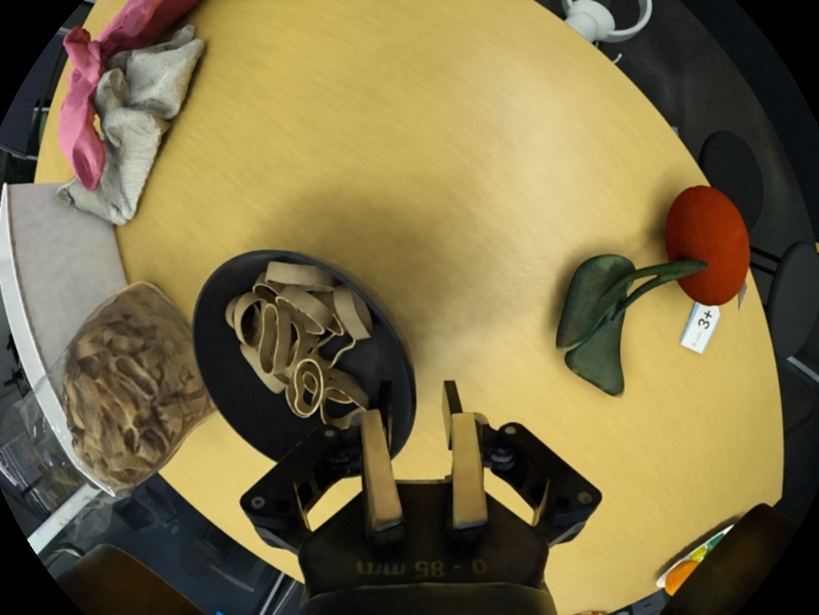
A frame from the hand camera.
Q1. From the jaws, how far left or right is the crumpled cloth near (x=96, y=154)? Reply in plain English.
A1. Estimate: 294 millimeters left.

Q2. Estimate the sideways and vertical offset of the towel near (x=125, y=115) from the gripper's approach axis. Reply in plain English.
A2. Aligning the claw with the towel near (x=125, y=115) in the gripper frame takes 262 millimeters left and 221 millimeters up.

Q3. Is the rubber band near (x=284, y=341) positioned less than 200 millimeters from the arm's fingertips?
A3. Yes

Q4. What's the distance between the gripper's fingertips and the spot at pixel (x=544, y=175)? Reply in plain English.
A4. roughly 164 millimeters

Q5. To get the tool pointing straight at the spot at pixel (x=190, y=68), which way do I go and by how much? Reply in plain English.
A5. 213 millimeters left and 264 millimeters up to line up with the spot at pixel (x=190, y=68).

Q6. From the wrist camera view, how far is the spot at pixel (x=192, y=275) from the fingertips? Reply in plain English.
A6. 250 millimeters, roughly.

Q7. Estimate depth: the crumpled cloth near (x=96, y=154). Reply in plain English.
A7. Looks like 152 millimeters.

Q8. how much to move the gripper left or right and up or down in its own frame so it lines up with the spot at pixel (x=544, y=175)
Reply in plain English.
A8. The alignment correction needed for the spot at pixel (x=544, y=175) in the gripper's frame is 85 millimeters right and 132 millimeters up.

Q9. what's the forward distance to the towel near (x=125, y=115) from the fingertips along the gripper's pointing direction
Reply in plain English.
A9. 50 millimeters in the pointing direction.

